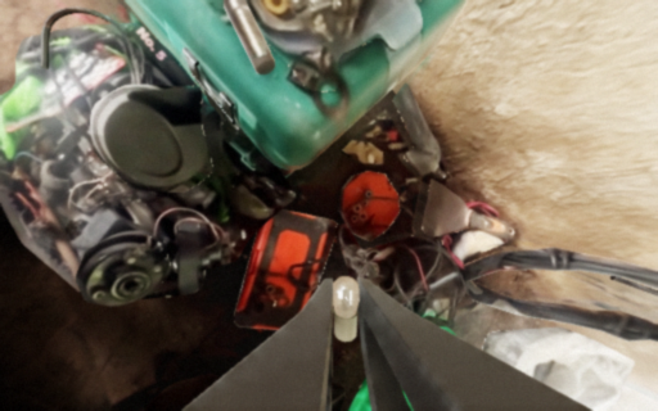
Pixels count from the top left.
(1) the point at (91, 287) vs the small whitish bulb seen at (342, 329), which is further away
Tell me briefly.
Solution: Farther: the point at (91, 287)
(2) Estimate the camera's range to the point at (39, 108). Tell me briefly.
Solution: I'd say 19.4 cm.
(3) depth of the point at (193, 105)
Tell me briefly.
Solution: About 16.7 cm.
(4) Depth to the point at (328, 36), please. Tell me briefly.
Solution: It's roughly 12.1 cm from the lens.
